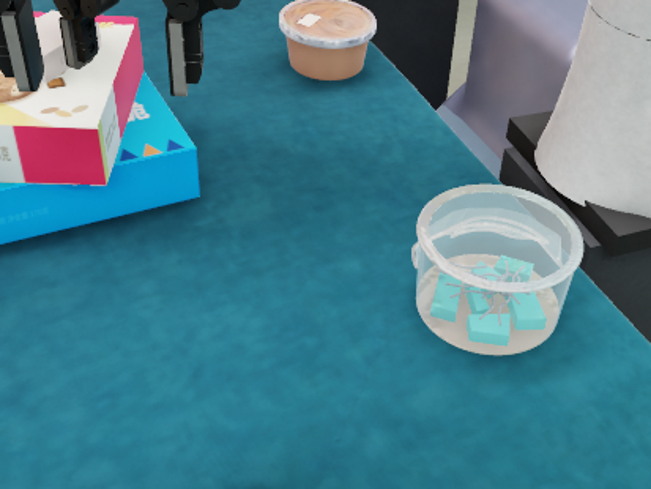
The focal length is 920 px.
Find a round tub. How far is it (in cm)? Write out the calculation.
Location: (341, 68)
Endpoints: (288, 56), (363, 62)
Apparent span = sqrt((363 - 288)^2 + (62 - 56)^2) = 75 px
Real span: about 6.9 cm
Depth = focal length * real span / apparent span = 920 * 6.9 / 75 = 84.6 cm
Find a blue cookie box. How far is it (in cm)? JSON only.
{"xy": [163, 167], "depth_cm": 65.5}
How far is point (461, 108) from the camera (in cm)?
110.7
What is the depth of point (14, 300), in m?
0.586
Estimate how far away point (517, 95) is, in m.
0.992
